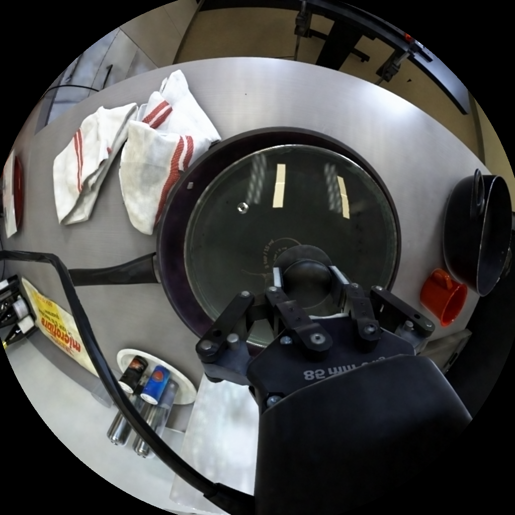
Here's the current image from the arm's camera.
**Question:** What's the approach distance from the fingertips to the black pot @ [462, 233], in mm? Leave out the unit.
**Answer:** 37

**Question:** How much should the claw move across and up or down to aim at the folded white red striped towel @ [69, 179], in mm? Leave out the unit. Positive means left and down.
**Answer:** 400, -143

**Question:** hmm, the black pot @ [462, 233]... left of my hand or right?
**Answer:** right

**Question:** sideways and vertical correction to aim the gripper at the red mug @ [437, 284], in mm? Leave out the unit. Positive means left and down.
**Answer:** -298, 55

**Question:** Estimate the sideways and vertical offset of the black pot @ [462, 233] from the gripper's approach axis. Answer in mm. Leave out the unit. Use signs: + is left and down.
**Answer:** -305, -52

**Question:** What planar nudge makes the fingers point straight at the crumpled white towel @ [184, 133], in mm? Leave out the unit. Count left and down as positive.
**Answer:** 130, -151

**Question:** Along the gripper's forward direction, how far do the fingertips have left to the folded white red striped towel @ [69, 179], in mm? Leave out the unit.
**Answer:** 67

